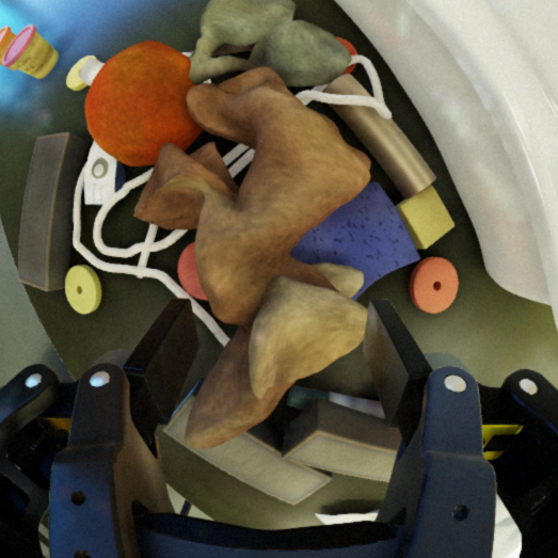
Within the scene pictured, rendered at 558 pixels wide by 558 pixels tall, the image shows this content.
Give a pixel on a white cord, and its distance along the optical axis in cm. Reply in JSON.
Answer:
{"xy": [144, 249], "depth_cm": 17.3}

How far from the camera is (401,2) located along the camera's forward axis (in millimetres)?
84

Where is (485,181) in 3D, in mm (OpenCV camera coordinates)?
(116, -53, 115)

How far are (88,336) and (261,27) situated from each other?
0.278 meters

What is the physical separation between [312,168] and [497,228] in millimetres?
119

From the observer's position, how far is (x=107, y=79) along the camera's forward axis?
0.097 meters

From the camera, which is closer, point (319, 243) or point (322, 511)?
point (319, 243)

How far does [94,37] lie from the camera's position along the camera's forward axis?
0.521 ft

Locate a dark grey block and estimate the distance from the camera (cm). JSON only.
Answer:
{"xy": [57, 152], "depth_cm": 14.9}

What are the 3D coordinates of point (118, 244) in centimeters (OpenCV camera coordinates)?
(-12.2, -2.4, 18.3)

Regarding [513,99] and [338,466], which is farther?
[338,466]

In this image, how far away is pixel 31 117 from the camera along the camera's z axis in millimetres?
172

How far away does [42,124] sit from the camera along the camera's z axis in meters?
0.173

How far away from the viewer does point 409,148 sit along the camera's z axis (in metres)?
0.141

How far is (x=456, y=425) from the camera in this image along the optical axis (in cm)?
3.6

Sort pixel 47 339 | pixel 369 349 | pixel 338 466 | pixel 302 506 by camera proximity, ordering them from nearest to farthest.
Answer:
pixel 369 349
pixel 338 466
pixel 302 506
pixel 47 339

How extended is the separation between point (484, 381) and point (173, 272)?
0.275 m

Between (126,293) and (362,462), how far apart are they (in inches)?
8.30

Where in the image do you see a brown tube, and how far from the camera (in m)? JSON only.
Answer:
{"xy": [397, 165], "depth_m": 0.147}

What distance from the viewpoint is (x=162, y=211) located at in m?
0.145
